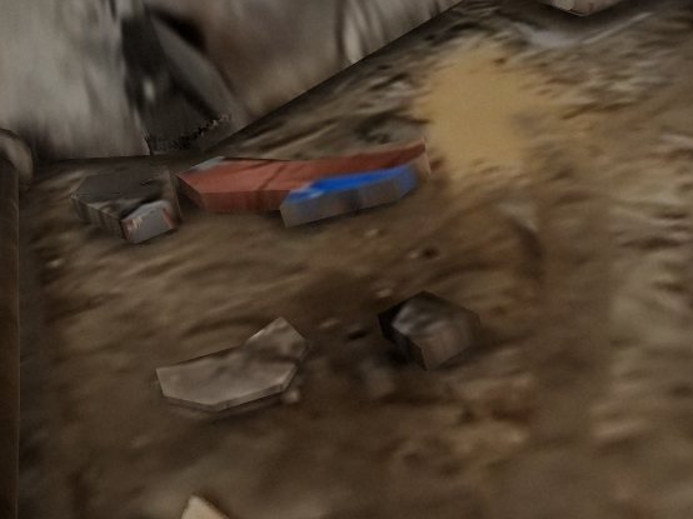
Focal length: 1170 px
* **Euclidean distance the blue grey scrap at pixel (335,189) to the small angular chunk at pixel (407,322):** 6.1 cm
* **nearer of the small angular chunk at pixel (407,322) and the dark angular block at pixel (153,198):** the small angular chunk
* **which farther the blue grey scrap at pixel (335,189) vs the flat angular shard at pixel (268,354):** the blue grey scrap
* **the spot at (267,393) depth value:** 22.1 cm
